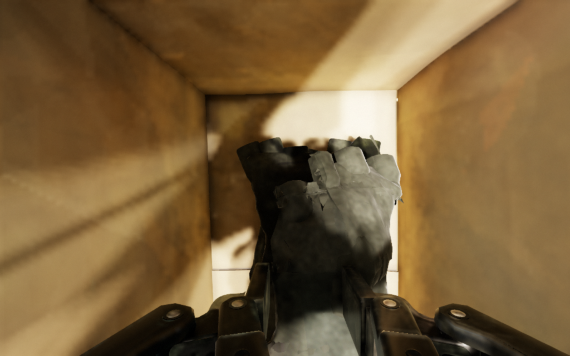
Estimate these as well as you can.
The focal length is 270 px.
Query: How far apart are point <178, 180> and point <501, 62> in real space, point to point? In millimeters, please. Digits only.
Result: 202
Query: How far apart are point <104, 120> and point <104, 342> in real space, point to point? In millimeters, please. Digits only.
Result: 95
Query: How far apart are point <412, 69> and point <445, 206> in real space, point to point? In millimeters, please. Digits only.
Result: 107
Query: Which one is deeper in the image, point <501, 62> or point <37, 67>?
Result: point <501, 62>
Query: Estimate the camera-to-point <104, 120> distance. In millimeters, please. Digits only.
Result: 123
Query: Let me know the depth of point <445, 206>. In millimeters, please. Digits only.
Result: 184
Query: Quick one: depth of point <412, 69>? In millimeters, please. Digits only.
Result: 210
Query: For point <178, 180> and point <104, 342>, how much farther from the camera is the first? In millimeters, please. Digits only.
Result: 128
